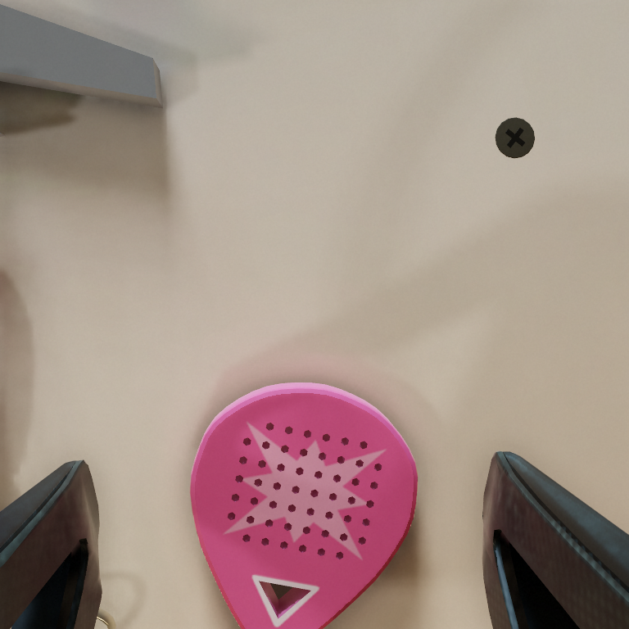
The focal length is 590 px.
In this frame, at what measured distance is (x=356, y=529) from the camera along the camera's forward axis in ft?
0.369

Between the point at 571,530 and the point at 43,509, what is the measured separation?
6.8 cm

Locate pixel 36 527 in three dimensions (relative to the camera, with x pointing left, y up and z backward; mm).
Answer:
(35, -27, -75)

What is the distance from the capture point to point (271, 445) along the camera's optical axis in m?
0.111

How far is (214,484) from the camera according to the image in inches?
4.36

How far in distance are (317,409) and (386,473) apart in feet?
0.059

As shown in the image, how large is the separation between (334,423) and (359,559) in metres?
0.027

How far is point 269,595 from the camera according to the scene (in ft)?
0.374

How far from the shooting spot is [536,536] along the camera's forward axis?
3.11 inches

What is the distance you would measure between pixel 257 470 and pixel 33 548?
0.146ft

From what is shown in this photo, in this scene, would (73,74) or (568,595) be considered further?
(73,74)

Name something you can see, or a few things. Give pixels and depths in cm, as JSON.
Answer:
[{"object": "pink paddle keychain", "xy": [297, 450], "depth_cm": 11.1}]

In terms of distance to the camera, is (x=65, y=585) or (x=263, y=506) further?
(x=263, y=506)

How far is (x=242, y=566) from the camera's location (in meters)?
0.112

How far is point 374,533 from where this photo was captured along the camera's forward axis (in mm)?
113

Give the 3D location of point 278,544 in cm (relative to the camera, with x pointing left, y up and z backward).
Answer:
(0.7, -4.3, -11.2)

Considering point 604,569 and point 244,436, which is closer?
point 604,569

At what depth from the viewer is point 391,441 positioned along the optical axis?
4.42 inches
